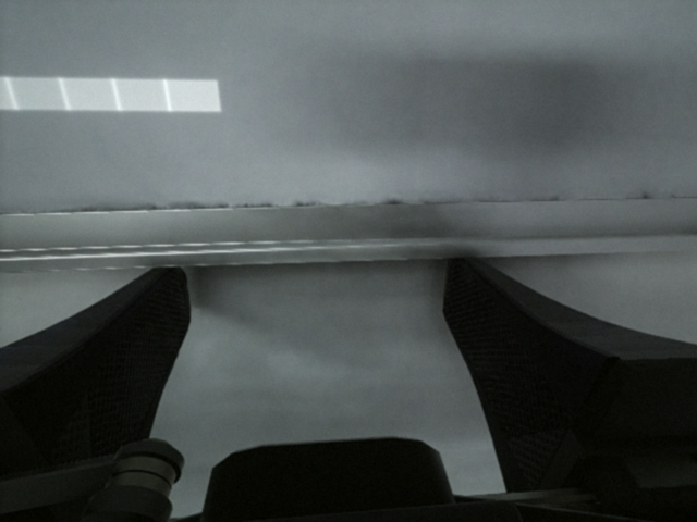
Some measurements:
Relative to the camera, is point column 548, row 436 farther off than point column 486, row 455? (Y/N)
N
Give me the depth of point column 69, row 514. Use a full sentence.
Point column 69, row 514 appears at a camera distance of 2.4 inches.
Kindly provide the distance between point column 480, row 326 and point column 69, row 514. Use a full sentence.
The straight-line distance between point column 480, row 326 and point column 69, row 514 is 3.8 inches.
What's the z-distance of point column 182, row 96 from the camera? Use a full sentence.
The picture puts point column 182, row 96 at a depth of 3.6 inches.
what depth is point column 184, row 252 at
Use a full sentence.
The picture puts point column 184, row 252 at a depth of 4.1 inches.
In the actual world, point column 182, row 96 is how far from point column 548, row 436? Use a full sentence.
Point column 182, row 96 and point column 548, row 436 sit about 4.5 inches from each other.
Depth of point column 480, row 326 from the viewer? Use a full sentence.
Point column 480, row 326 lies at roughly 3.9 inches from the camera.
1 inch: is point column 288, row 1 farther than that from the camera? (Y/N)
Y
